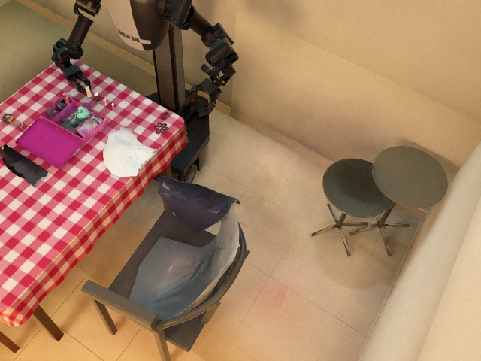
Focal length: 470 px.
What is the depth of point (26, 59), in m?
3.710
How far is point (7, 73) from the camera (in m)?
3.616
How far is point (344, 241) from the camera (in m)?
2.903
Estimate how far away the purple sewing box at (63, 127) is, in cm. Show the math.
Physical size ≈ 37.1 cm
Endpoints: (36, 156), (88, 103)
Apparent size = √((88 − 36)² + (156 − 103)²) = 74 px
Depth = focal length × physical size ÷ apparent size = 470 × 37.1 ÷ 74 = 235.6 cm
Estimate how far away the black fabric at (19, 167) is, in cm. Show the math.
Physical size ≈ 9.0 cm
Endpoints: (15, 174), (26, 158)
Apparent size = √((26 − 15)² + (174 − 158)²) = 19 px
Depth = focal length × physical size ÷ apparent size = 470 × 9.0 ÷ 19 = 222.6 cm
